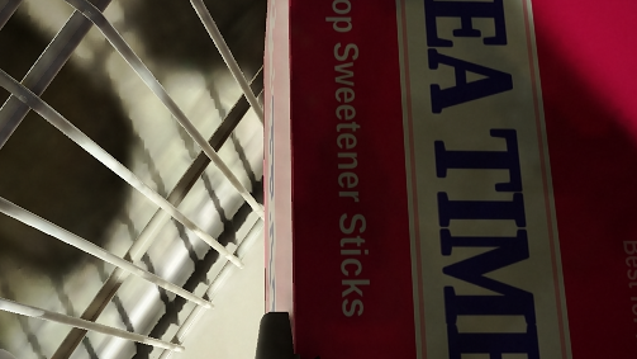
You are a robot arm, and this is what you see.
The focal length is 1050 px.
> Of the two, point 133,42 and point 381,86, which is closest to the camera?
point 381,86
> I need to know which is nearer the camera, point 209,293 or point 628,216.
point 628,216
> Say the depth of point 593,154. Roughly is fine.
16 centimetres
